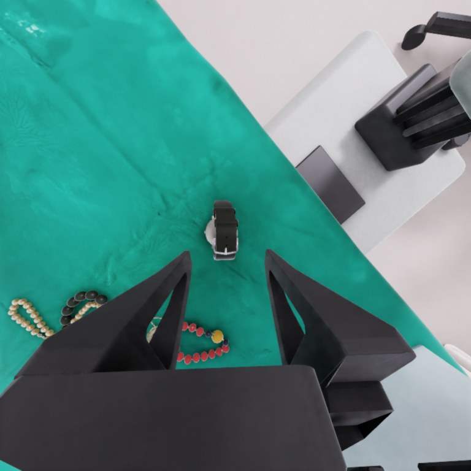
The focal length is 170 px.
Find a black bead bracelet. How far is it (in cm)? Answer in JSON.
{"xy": [70, 305], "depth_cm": 20.9}
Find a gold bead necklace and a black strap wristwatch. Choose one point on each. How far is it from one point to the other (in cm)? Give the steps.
Gold bead necklace: at (19, 320), depth ≈ 21.5 cm
Black strap wristwatch: at (227, 230), depth ≈ 14.3 cm
Difference in the image plane ≈ 28.8 cm
Depth difference = 21.5 - 14.3 = 7.2 cm
Total distance = sqrt(difference in the image plane^2 + depth difference^2) = sqrt(28.8^2 + 7.2^2) = 29.7 cm
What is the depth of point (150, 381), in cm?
3.7
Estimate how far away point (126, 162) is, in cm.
19.4
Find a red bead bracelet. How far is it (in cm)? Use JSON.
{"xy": [218, 336], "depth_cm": 21.8}
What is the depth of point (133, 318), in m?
0.053
